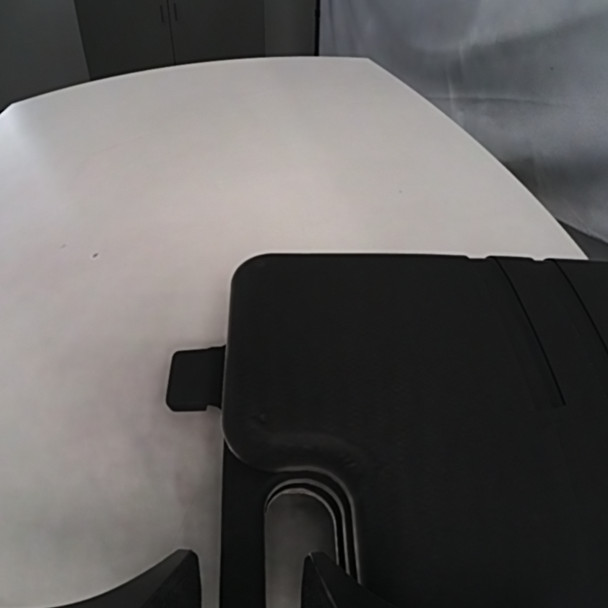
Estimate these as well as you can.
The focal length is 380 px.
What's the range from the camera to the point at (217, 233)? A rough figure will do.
25 cm

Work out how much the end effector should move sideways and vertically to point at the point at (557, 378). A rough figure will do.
11 cm to the right; 5 cm up

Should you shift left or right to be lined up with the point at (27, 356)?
left

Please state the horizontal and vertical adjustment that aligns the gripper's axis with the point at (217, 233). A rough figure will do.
3 cm to the left; 14 cm up

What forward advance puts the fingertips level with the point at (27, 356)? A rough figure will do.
9 cm

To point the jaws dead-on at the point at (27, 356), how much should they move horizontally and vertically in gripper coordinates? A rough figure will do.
13 cm to the left; 6 cm up

